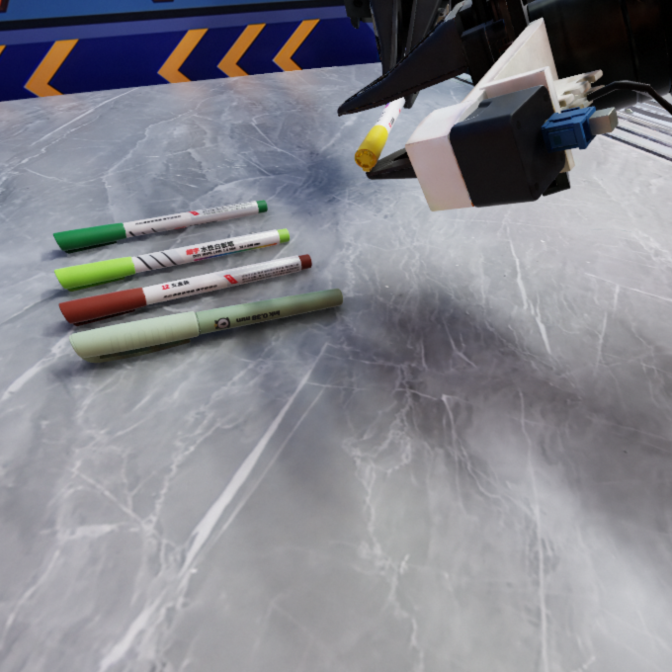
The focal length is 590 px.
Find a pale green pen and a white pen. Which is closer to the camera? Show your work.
Pale green pen: pixel (286, 304), depth ≈ 31.7 cm
White pen: pixel (243, 244), depth ≈ 38.0 cm
Comparison: 31.7 < 38.0
Closer to the camera: pale green pen
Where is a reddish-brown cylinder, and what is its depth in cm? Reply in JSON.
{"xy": [77, 316], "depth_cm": 31.0}
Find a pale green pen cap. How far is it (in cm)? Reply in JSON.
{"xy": [130, 346], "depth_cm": 28.7}
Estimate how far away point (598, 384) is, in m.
0.281
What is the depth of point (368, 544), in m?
0.210
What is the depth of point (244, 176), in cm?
49.4
